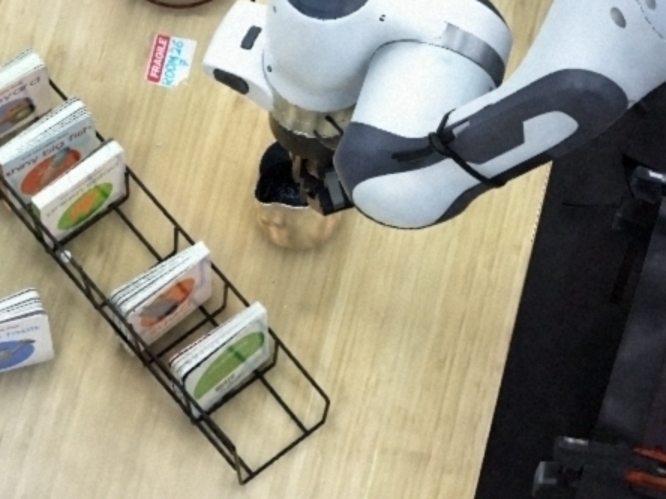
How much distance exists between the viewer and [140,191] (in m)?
2.326

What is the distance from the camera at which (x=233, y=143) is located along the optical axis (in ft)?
7.696

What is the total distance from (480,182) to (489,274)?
0.470 meters

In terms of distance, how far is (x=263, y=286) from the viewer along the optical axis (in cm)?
229.5

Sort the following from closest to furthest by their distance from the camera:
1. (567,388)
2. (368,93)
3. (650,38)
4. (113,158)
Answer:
(650,38)
(368,93)
(113,158)
(567,388)

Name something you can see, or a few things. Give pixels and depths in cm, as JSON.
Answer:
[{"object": "black wire rack", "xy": [38, 222], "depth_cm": 219.3}]

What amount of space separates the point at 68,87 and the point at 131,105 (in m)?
0.059

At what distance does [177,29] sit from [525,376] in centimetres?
84.6

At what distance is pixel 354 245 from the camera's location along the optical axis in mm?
2312

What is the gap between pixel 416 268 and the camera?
7.564 feet

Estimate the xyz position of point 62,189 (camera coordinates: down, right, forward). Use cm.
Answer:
(-5.0, -22.4, 221.2)

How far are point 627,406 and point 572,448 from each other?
86mm

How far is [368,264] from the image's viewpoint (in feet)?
7.565

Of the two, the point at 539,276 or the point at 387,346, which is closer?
the point at 387,346

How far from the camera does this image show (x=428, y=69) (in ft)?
6.159

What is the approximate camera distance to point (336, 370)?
226.8 centimetres

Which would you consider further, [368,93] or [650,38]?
[368,93]

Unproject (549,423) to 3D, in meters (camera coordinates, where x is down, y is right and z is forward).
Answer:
(0.198, 0.247, 3.050)
